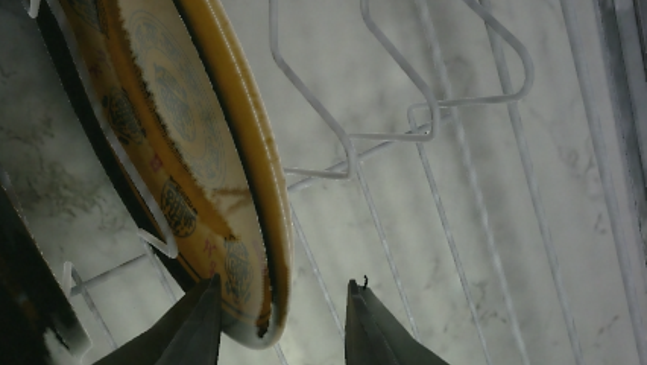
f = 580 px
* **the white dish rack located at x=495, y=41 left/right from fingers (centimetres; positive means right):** +7.3
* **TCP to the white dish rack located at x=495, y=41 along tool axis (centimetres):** 10.5
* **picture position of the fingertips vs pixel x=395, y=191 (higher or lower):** lower
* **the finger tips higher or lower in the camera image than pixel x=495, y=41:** lower
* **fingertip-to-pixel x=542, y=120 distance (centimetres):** 19.9
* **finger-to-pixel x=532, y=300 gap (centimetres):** 21.2
